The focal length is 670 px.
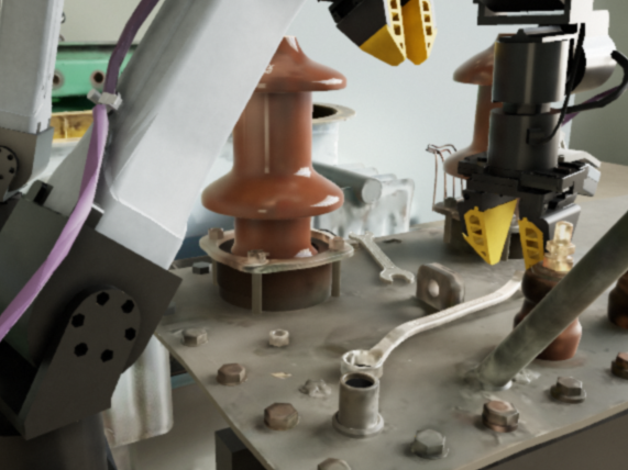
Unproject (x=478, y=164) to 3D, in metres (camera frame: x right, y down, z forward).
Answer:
(0.143, -0.062, 0.590)

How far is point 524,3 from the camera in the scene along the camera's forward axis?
0.53 m

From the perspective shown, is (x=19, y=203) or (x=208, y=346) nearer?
(x=19, y=203)

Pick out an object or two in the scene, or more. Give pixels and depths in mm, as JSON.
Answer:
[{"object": "grey metal lug", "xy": [434, 289], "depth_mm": 631}, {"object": "silver open end wrench", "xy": [400, 273], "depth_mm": 694}, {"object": "clamp ring", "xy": [308, 281], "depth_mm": 608}, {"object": "silver ring spanner", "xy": [374, 360], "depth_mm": 502}]

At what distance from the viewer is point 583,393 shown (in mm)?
471

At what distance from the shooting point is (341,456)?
0.40m

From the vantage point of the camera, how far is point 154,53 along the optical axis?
1.032 ft

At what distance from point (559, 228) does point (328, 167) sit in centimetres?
71.8

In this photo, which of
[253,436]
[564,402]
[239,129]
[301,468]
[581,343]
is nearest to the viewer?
[301,468]

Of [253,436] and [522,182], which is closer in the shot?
[253,436]

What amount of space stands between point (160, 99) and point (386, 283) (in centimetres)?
41.8

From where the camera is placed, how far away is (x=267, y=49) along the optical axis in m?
0.34

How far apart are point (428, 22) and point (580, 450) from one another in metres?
0.45

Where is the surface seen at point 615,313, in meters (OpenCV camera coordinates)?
(0.259, 0.068, 0.591)

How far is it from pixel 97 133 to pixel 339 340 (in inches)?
12.26

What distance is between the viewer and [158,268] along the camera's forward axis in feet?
1.01

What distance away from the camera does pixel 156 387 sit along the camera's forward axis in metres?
1.08

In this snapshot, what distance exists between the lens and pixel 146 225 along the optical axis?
0.992ft
